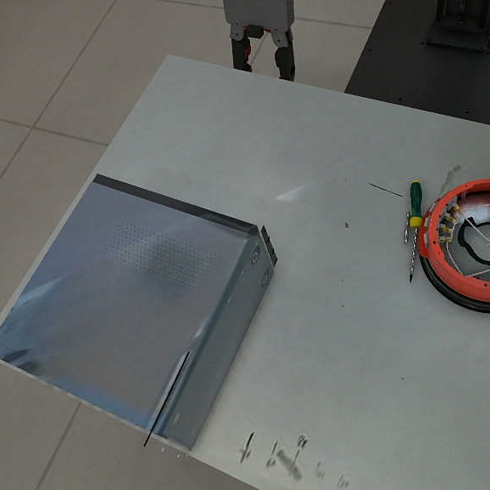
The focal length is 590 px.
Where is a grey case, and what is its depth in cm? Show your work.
Location: (185, 302)
Edge pixels: (87, 401), (203, 207)
Size in the image = sqrt((203 - 87)^2 + (401 - 207)^2) = 226 px
Physical size: about 36.8 cm
Distance from the camera = focal length * physical size / size in the image = 590 * 36.8 / 226 = 96.1 cm
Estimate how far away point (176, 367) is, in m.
0.905
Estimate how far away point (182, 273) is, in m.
0.976
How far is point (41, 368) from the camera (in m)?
0.942
